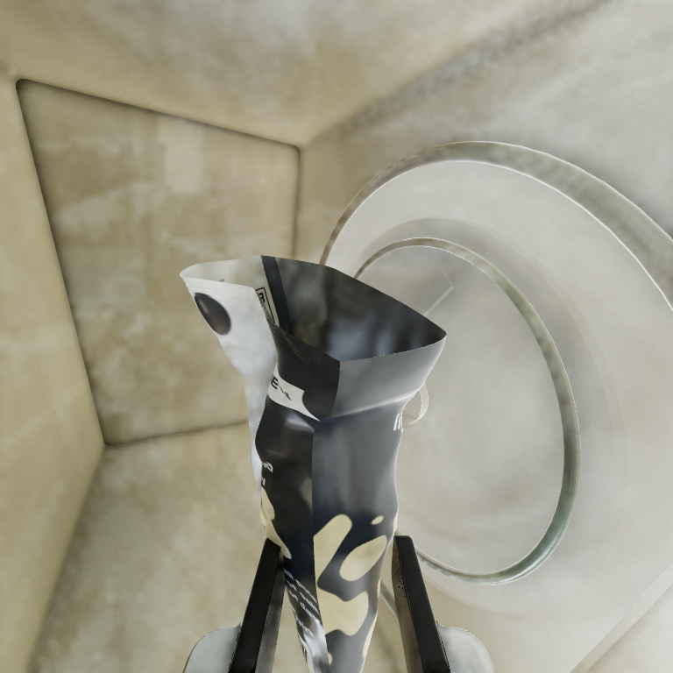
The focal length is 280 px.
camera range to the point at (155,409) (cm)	33.5
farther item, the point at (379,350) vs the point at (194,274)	point at (379,350)
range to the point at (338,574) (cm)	9.8
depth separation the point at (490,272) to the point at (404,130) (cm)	5.4
